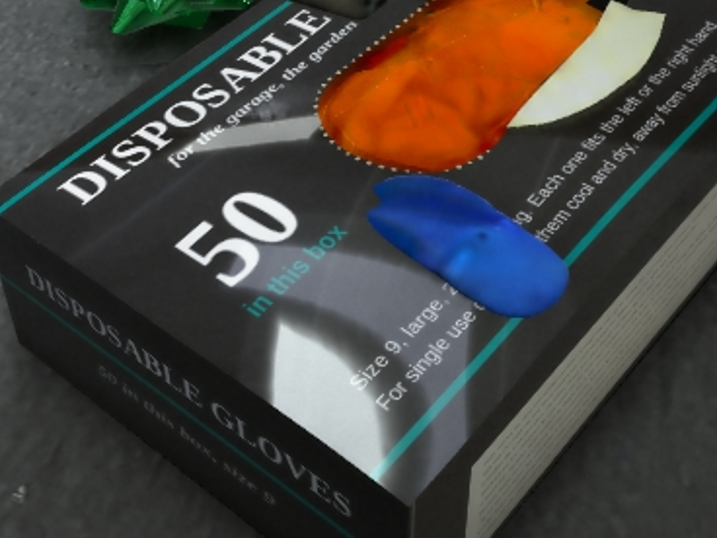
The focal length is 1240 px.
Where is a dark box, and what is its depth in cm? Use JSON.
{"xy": [191, 342], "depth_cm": 26.5}
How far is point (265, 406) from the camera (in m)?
0.253
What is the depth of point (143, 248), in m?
0.286
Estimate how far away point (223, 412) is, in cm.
27.0
